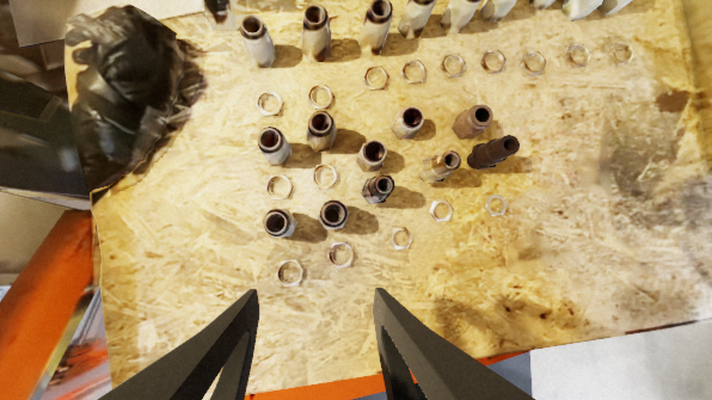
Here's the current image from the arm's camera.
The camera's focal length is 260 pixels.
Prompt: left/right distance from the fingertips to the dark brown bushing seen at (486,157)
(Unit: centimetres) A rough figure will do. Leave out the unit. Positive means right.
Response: 16

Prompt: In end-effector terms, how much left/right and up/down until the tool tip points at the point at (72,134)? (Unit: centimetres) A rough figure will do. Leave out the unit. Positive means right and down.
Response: (-33, -3)

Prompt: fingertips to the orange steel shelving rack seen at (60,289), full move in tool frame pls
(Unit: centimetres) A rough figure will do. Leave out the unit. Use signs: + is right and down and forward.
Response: (-22, 7, 9)

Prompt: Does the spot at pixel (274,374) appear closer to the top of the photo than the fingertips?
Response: no

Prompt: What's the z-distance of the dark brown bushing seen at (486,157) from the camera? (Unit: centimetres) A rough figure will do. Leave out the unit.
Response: 24

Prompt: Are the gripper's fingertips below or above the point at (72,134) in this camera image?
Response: below

